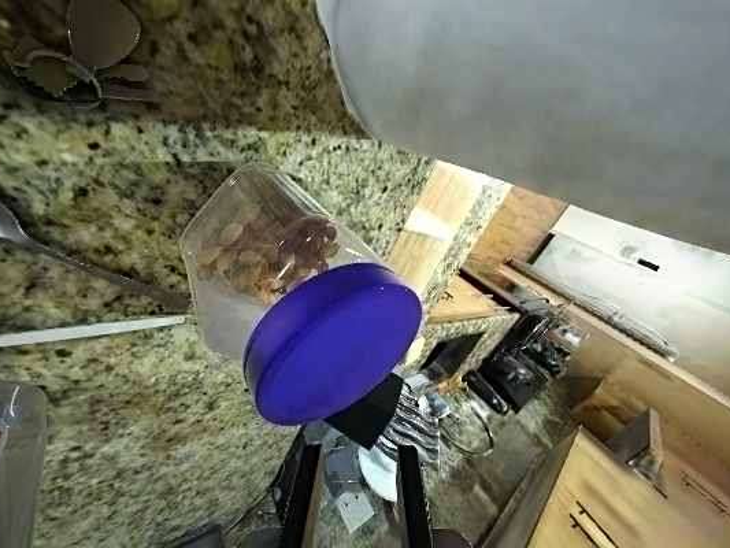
3D distance between the spot at pixel column 114, row 280 and the spot at pixel column 158, row 474 = 13.8 inches
far object the spot at pixel column 30, row 82 vs the spot at pixel column 333, row 152 = the spot at pixel column 333, row 152
estimated depth of the spot at pixel column 304, row 300 = 4.9 inches
viewer distance to the spot at pixel column 114, row 280 = 8.3 inches
